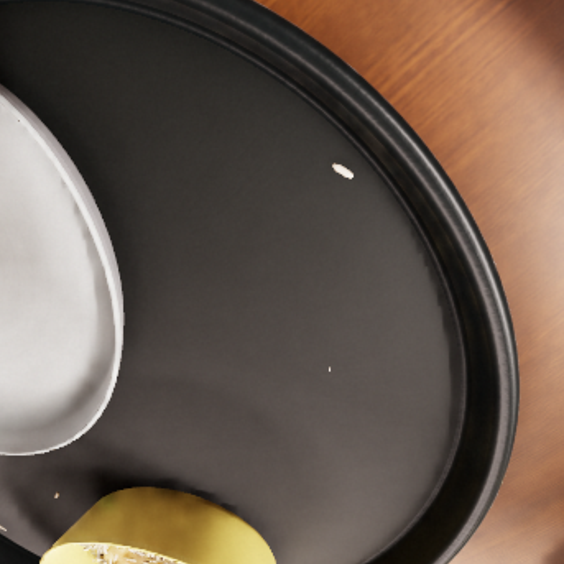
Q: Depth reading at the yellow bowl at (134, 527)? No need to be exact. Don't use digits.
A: Nine inches.
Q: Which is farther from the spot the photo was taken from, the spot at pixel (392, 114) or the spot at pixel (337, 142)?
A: The spot at pixel (337, 142).
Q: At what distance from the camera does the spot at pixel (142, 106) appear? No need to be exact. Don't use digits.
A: Seven inches.
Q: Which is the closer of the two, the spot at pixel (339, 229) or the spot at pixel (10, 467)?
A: The spot at pixel (339, 229).
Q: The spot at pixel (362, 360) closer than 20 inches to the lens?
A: Yes.
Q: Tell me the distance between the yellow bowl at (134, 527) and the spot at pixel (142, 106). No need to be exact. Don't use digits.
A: Seven inches.
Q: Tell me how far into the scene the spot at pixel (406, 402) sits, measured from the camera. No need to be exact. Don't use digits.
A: Nine inches.
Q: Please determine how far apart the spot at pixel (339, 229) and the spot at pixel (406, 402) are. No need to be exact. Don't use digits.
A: Three inches.
